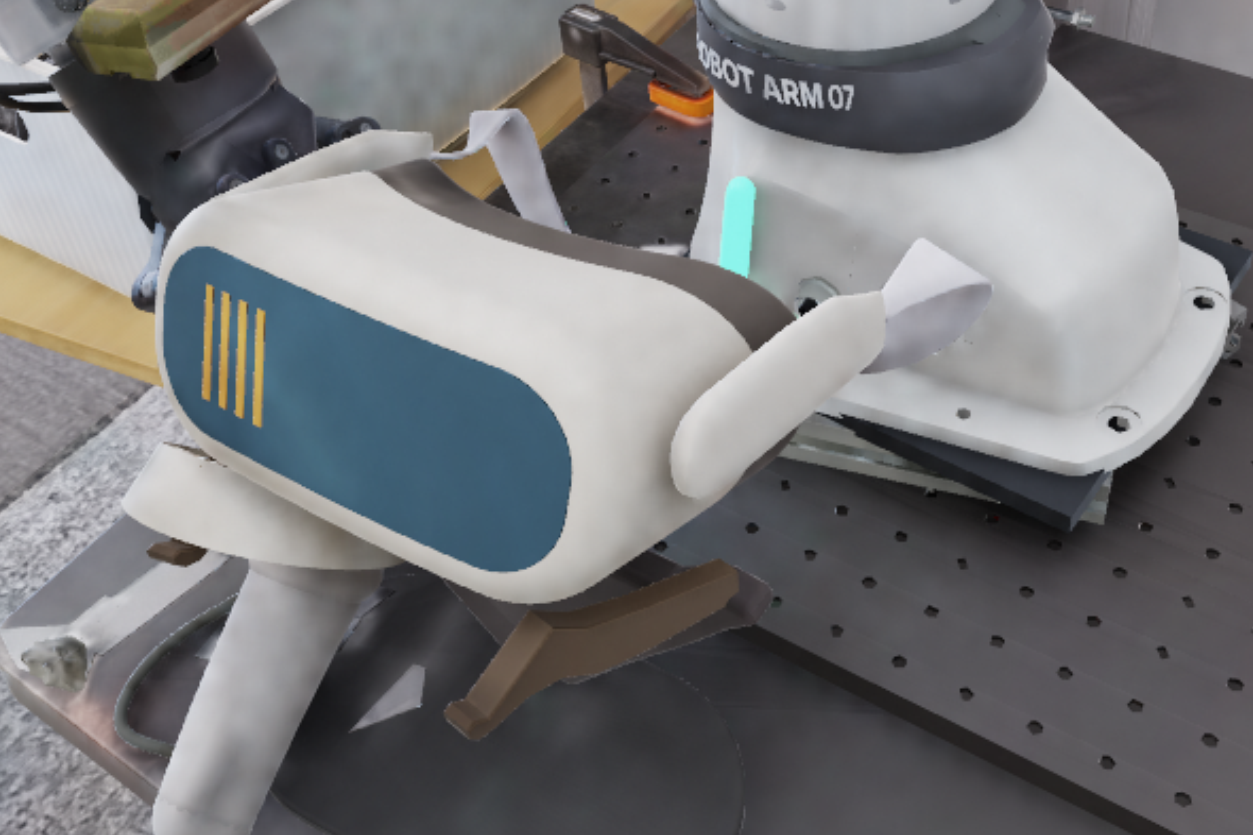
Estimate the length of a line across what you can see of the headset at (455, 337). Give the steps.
True size ≈ 18.1 cm
Endpoints: (168, 245), (787, 443)
Apparent size = sqrt((787 - 168)^2 + (443 - 245)^2) = 650 px
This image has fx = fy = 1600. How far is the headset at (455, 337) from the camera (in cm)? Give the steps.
Depth = focal length * true size / apparent size = 1600 * 18.1 / 650 = 44.6 cm
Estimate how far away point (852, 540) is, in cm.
60.6
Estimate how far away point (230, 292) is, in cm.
43.9
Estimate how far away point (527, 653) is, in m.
0.42
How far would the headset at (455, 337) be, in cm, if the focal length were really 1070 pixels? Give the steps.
Depth = focal length * true size / apparent size = 1070 * 18.1 / 650 = 29.8 cm
